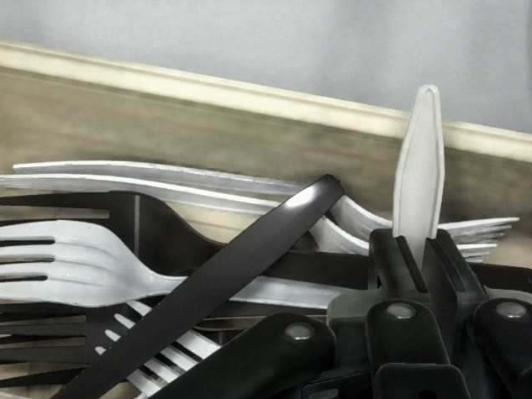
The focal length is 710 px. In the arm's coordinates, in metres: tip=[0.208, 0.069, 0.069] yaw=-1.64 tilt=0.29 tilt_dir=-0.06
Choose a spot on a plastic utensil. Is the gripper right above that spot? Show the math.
Plastic utensil: pixel (194, 196)
Going straight down, the gripper lands at: (387, 250)
Offset right in the picture ≈ -0.055 m
Offset up in the picture ≈ 0.014 m
Picture right, in the arm's axes = (cos(yaw), sin(yaw)) = (cos(-1.64), sin(-1.64)) = (-0.069, -0.998)
Picture up, in the arm's axes = (-sin(yaw), cos(yaw)) = (0.998, -0.069)
Move = offset right * picture right + offset up * picture up = -0.055 * (-0.069, -0.998) + 0.014 * (0.998, -0.069) = (0.018, 0.054) m
New position = tip + move = (0.208, 0.069) + (0.018, 0.054) = (0.226, 0.123) m
Distance to move = sqrt(0.018^2 + 0.054^2) = 0.057 m
Lined up (within 0.02 m)? 0.057 >= 0.02, so no
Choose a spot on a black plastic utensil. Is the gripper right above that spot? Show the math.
Black plastic utensil: pixel (59, 375)
Going straight down, the gripper lands at: (387, 250)
Offset right in the picture ≈ -0.098 m
Offset up in the picture ≈ -0.040 m
Picture right, in the arm's axes = (cos(yaw), sin(yaw)) = (cos(-1.64), sin(-1.64)) = (-0.069, -0.998)
Picture up, in the arm's axes = (-sin(yaw), cos(yaw)) = (0.998, -0.069)
Move = offset right * picture right + offset up * picture up = -0.098 * (-0.069, -0.998) + (-0.040) * (0.998, -0.069) = (-0.033, 0.101) m
New position = tip + move = (0.208, 0.069) + (-0.033, 0.101) = (0.175, 0.170) m
Distance to move = sqrt((-0.033)^2 + 0.101^2) = 0.106 m
Lined up (within 0.02 m)? 0.106 >= 0.02, so no
